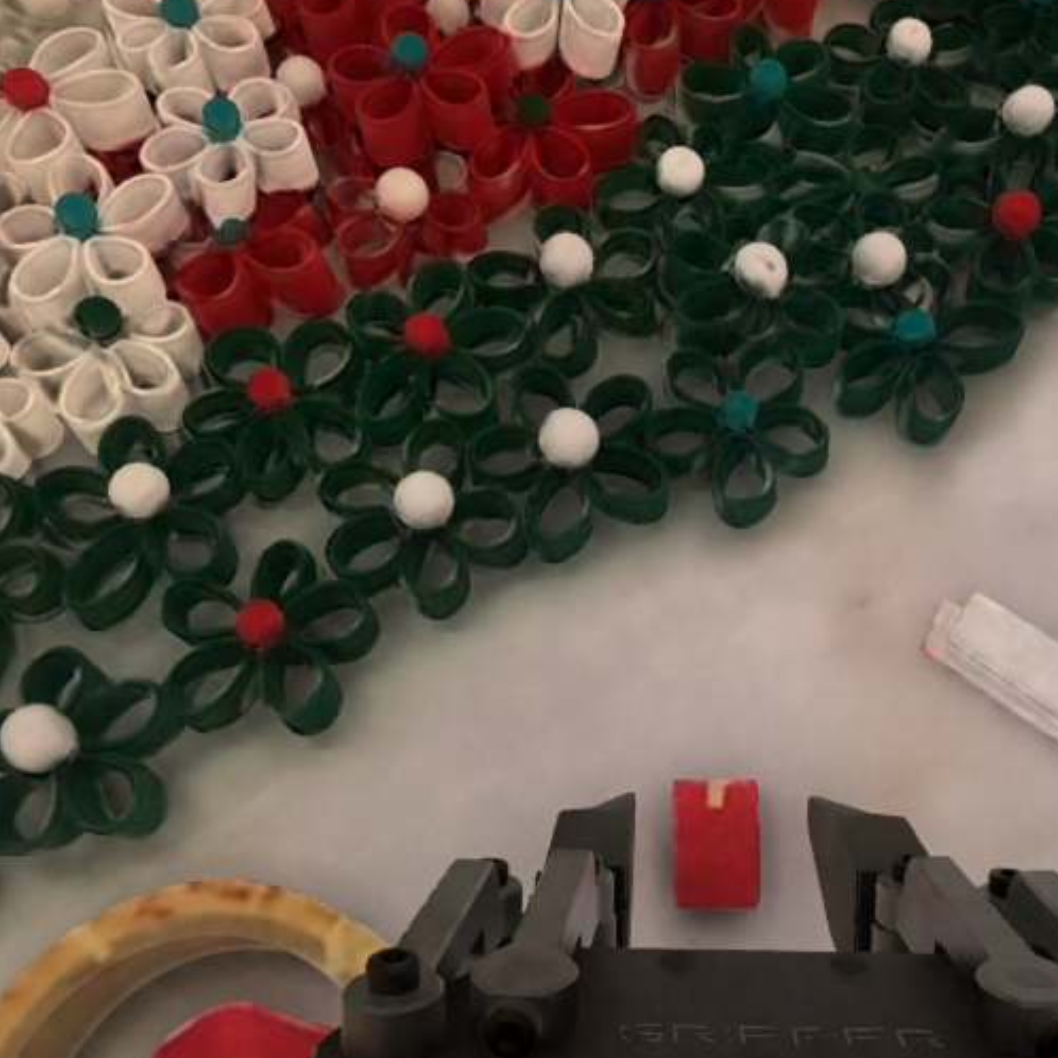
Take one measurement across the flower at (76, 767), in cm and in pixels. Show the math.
True size ~ 4.0 cm
Edges: (76, 647), (76, 842)
Size in the image = 842 - 647 = 195 px
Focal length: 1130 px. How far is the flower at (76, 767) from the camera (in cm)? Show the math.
Depth = focal length * true size / size in the image = 1130 * 4.0 / 195 = 23.2 cm
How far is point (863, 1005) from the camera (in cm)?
12.3
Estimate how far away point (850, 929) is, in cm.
17.1
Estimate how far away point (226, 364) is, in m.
0.289
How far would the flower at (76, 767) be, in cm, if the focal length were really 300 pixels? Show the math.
Depth = focal length * true size / size in the image = 300 * 4.0 / 195 = 6.2 cm
